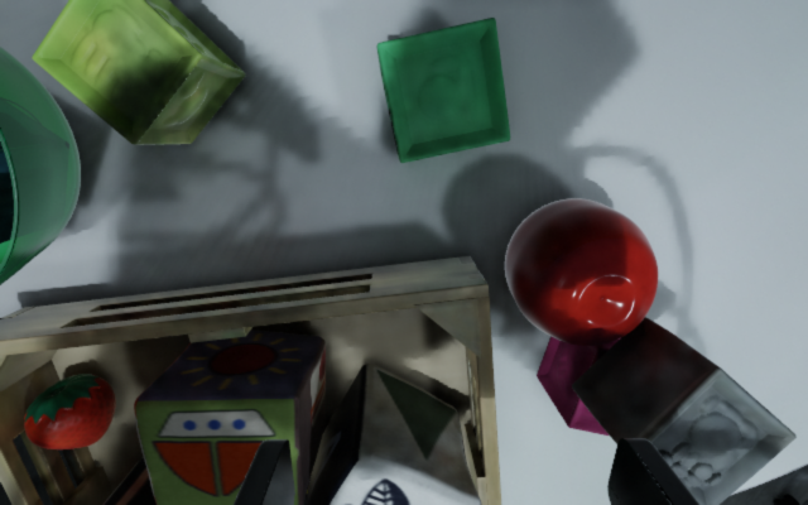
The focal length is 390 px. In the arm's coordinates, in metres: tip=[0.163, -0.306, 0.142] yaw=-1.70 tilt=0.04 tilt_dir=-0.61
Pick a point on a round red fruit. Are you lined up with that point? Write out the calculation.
Round red fruit: at (585, 298)
Going straight down, the gripper lands at: (425, 302)
Offset right in the picture ≈ 0.075 m
Offset up in the picture ≈ 0.011 m
Picture right, in the arm's axes = (cos(yaw), sin(yaw)) = (cos(-1.70), sin(-1.70)) = (-0.129, -0.992)
Picture up, in the arm's axes = (-sin(yaw), cos(yaw)) = (0.992, -0.129)
Move = offset right × picture right + offset up × picture up = 0.075 × (-0.129, -0.992) + 0.011 × (0.992, -0.129) = (0.001, -0.076) m
Goal = tip + move = (0.163, -0.306) + (0.001, -0.076) = (0.164, -0.382) m
Distance to move = √(0.001² + (-0.076)²) = 0.076 m
Lined up (within 0.02 m)? 0.076 ≥ 0.02, so no
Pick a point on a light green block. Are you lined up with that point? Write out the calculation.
Light green block: at (173, 83)
Going straight down, the gripper lands at: (425, 302)
Offset right in the picture ≈ -0.115 m
Offset up in the picture ≈ 0.109 m
Picture right, in the arm's axes = (cos(yaw), sin(yaw)) = (cos(-1.70), sin(-1.70)) = (-0.129, -0.992)
Picture up, in the arm's axes = (-sin(yaw), cos(yaw)) = (0.992, -0.129)
Move = offset right × picture right + offset up × picture up = -0.115 × (-0.129, -0.992) + 0.109 × (0.992, -0.129) = (0.123, 0.100) m
Goal = tip + move = (0.163, -0.306) + (0.123, 0.100) = (0.286, -0.206) m
Distance to move = √(0.123² + 0.100²) = 0.159 m
Lined up (within 0.02 m)? 0.159 ≥ 0.02, so no
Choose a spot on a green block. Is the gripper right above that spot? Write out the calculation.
Green block: at (457, 71)
Going straight down, the gripper lands at: (425, 302)
Offset right in the picture ≈ 0.013 m
Offset up in the picture ≈ 0.115 m
Picture right, in the arm's axes = (cos(yaw), sin(yaw)) = (cos(-1.70), sin(-1.70)) = (-0.129, -0.992)
Picture up, in the arm's axes = (-sin(yaw), cos(yaw)) = (0.992, -0.129)
Move = offset right × picture right + offset up × picture up = 0.013 × (-0.129, -0.992) + 0.115 × (0.992, -0.129) = (0.112, -0.028) m
Goal = tip + move = (0.163, -0.306) + (0.112, -0.028) = (0.275, -0.334) m
Distance to move = √(0.112² + (-0.028)²) = 0.115 m
Lined up (within 0.02 m)? 0.115 ≥ 0.02, so no
